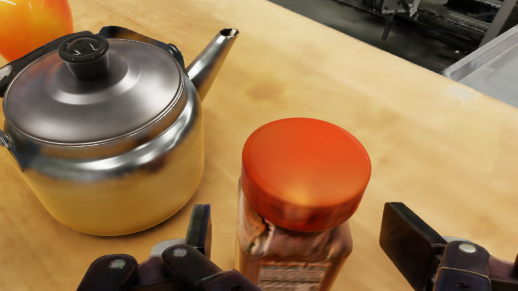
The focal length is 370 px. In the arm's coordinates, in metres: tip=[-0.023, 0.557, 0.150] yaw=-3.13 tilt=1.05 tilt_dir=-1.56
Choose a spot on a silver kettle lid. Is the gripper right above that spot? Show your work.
Silver kettle lid: at (90, 94)
Going straight down, the gripper lands at: (280, 267)
Error right in the picture: about -0.097 m
Error up in the picture: about 0.054 m
Picture right, in the arm's axes = (cos(yaw), sin(yaw)) = (cos(-3.13), sin(-3.13)) = (-1.000, -0.012)
Picture up, in the arm's axes = (-sin(yaw), cos(yaw)) = (0.012, -1.000)
Move = error right * picture right + error up * picture up = -0.097 * (-1.000, -0.012) + 0.054 * (0.012, -1.000) = (0.098, -0.053) m
Goal = tip + move = (-0.023, 0.557) + (0.098, -0.053) = (0.075, 0.504) m
Length of the move = sqrt(0.098^2 + (-0.053)^2) = 0.111 m
Lined up (within 0.02 m)? 0.111 >= 0.02, so no
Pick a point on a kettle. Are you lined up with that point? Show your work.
Kettle: at (70, 178)
Going straight down, the gripper lands at: (280, 267)
Error right in the picture: about -0.107 m
Error up in the picture: about 0.019 m
Picture right, in the arm's axes = (cos(yaw), sin(yaw)) = (cos(-3.13), sin(-3.13)) = (-1.000, -0.012)
Picture up, in the arm's axes = (-sin(yaw), cos(yaw)) = (0.012, -1.000)
Move = error right * picture right + error up * picture up = -0.107 * (-1.000, -0.012) + 0.019 * (0.012, -1.000) = (0.107, -0.018) m
Goal = tip + move = (-0.023, 0.557) + (0.107, -0.018) = (0.084, 0.539) m
Length of the move = sqrt(0.107^2 + (-0.018)^2) = 0.109 m
Lined up (within 0.02 m)? 0.109 >= 0.02, so no
